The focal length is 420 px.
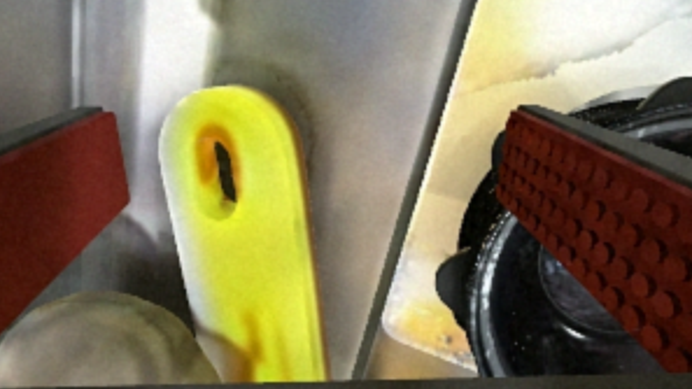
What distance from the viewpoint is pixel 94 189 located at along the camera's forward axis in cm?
7.9

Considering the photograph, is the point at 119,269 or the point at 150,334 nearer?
the point at 150,334

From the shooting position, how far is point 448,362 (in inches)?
12.40

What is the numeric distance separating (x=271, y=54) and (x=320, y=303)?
0.195 feet

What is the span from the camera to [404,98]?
87 mm

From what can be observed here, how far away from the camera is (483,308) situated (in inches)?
8.60

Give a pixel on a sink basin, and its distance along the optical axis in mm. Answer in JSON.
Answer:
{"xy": [394, 357], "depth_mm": 306}

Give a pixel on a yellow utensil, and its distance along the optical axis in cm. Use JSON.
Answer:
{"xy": [236, 273], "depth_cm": 9.5}

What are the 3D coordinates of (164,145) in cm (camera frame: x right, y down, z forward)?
(-4.0, -1.1, 8.9)

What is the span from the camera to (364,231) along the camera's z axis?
0.323 ft

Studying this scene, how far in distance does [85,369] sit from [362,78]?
7.9 cm

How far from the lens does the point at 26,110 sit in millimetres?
88

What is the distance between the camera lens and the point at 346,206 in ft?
0.320

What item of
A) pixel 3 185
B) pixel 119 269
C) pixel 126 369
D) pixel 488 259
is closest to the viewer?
pixel 3 185

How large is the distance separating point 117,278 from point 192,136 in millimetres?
52

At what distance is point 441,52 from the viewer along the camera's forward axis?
0.082 meters

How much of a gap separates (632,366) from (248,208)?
0.937ft

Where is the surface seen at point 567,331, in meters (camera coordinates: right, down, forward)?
(0.139, 0.086, 0.280)

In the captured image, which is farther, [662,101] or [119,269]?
[662,101]
